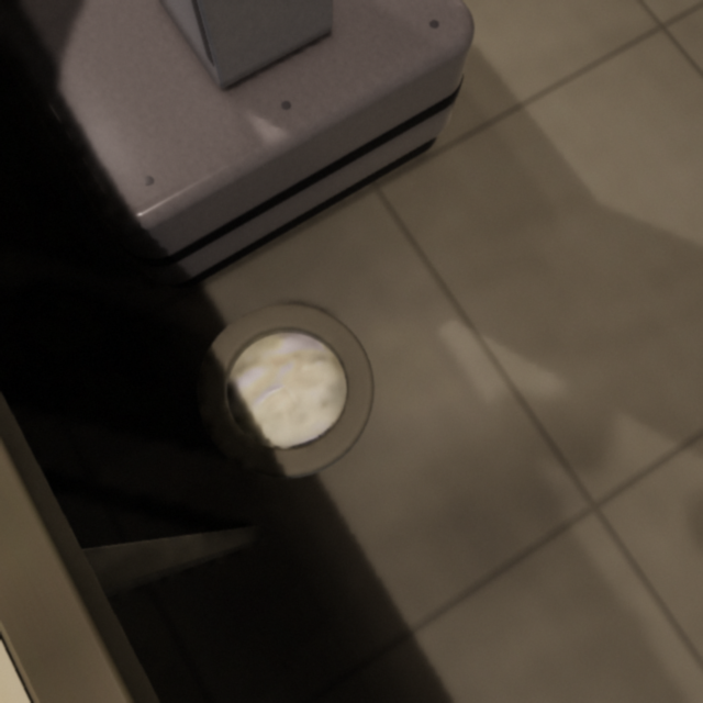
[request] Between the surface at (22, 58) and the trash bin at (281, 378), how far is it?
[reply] 20.0 inches
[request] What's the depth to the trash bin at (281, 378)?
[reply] 28.1 inches
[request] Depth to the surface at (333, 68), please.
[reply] 31.9 inches
